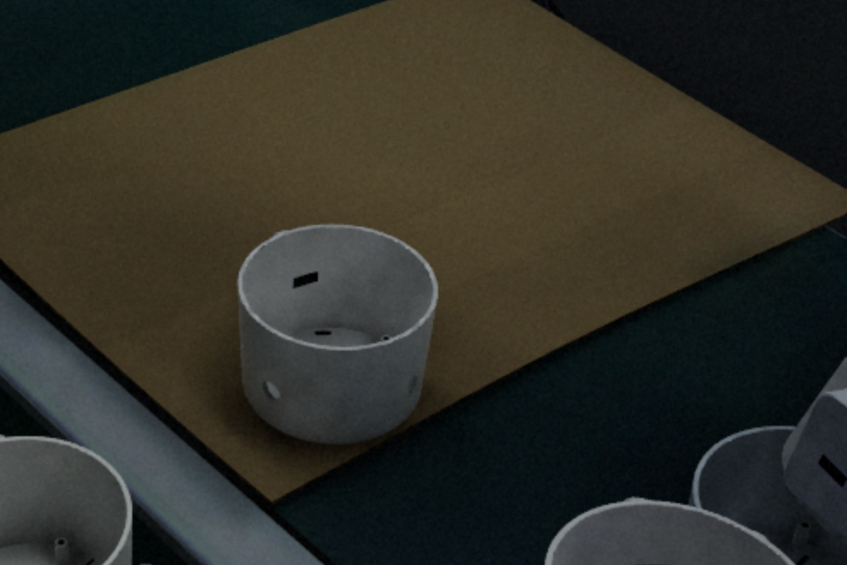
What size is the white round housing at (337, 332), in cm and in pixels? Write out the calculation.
True size ≈ 10.3 cm
Edges: (337, 225), (337, 444)
Size in the image = 444 − 225 = 219 px
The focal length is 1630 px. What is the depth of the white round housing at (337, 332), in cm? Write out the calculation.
Depth = focal length × true size / size in the image = 1630 × 10.3 / 219 = 76.7 cm
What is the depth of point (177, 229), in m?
0.843
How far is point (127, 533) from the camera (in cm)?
61.6
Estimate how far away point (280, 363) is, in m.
0.697
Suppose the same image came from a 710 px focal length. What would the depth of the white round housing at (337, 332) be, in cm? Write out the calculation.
Depth = focal length × true size / size in the image = 710 × 10.3 / 219 = 33.4 cm
